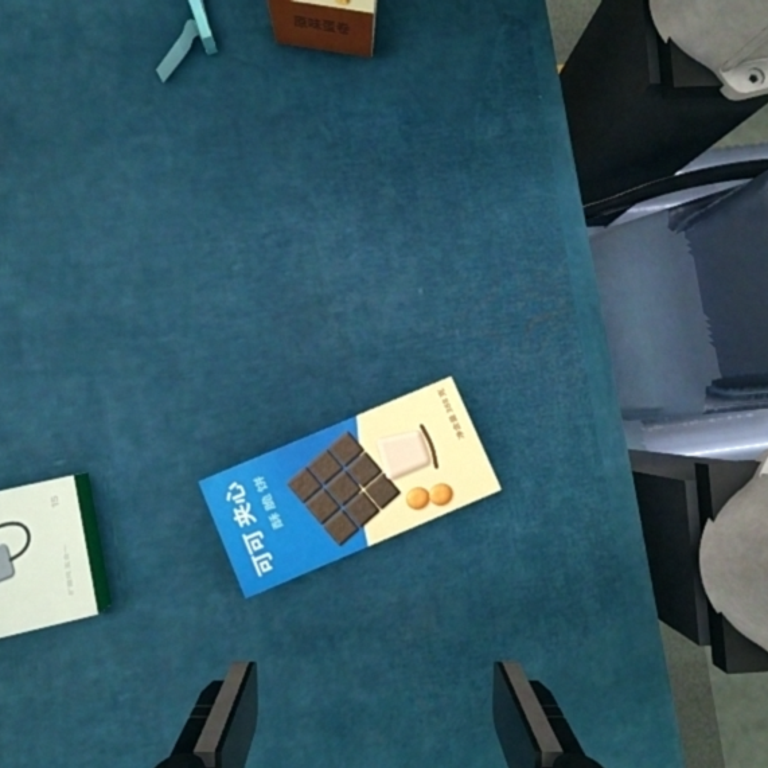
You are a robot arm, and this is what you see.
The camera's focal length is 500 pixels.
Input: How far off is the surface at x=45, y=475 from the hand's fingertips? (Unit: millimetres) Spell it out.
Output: three hundred eighty millimetres
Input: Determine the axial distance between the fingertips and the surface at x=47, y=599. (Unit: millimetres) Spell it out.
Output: two hundred twenty-eight millimetres
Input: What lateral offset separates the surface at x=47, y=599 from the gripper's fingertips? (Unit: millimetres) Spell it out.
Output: left by two hundred fifty-three millimetres
